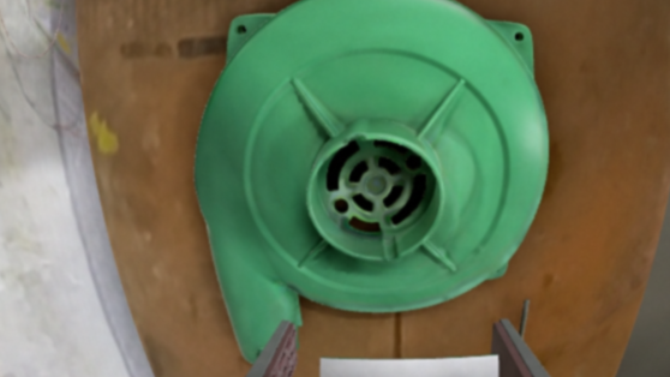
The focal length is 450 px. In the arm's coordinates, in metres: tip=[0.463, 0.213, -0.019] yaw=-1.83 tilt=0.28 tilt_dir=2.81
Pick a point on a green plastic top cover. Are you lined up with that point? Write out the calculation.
Green plastic top cover: pixel (443, 83)
Spot straight below the gripper: (395, 272)
Offset right in the picture: about 0.020 m
Offset up in the picture: about 0.096 m
Picture right, in the arm's axes = (cos(yaw), sin(yaw)) = (cos(-1.83), sin(-1.83)) = (-0.256, -0.967)
Picture up, in the arm's axes = (-sin(yaw), cos(yaw)) = (0.967, -0.256)
Move = offset right * picture right + offset up * picture up = 0.020 * (-0.256, -0.967) + 0.096 * (0.967, -0.256) = (0.088, -0.044) m
New position = tip + move = (0.463, 0.213) + (0.088, -0.044) = (0.551, 0.169) m
Length of the move = sqrt(0.088^2 + (-0.044)^2) = 0.098 m
Lined up (within 0.02 m)? 0.098 >= 0.02, so no
